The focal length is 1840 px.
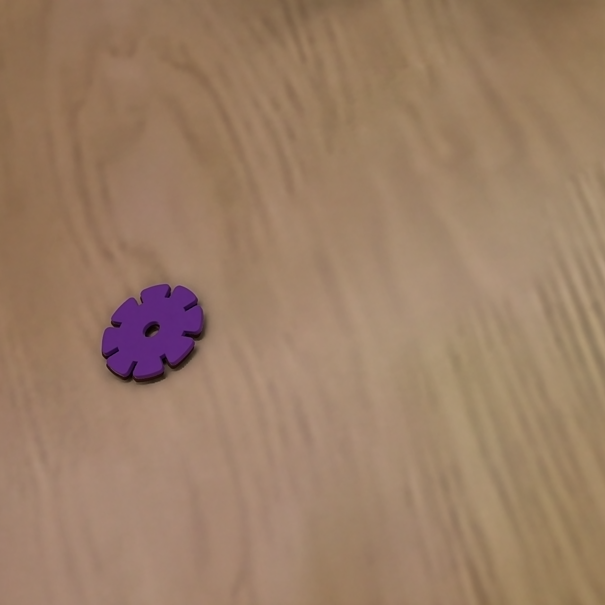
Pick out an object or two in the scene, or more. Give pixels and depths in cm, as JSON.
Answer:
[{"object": "purple snowflake block", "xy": [139, 316], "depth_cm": 55.2}]

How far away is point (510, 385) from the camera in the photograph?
489 mm

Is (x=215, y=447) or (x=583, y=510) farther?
(x=215, y=447)

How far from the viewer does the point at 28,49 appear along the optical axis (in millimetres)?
660

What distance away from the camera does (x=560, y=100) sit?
1.777 feet

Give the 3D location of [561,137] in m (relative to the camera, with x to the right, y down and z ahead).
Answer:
(0.075, -0.048, 0.533)

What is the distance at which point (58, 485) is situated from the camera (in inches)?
20.96

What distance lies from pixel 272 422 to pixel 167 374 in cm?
4.3

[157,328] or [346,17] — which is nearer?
[157,328]

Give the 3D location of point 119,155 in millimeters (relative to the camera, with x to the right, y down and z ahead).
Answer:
(-60, -48, 606)

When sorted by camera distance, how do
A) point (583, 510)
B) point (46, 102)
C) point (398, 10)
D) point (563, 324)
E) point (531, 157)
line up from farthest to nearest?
1. point (46, 102)
2. point (398, 10)
3. point (531, 157)
4. point (563, 324)
5. point (583, 510)

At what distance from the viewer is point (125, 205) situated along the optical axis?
1.940 ft

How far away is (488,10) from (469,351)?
13.0 cm

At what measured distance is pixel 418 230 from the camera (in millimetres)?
534

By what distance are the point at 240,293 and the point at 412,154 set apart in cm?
6.6

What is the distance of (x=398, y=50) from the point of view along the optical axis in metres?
0.582

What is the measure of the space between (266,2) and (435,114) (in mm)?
93

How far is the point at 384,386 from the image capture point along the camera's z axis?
50.6 centimetres
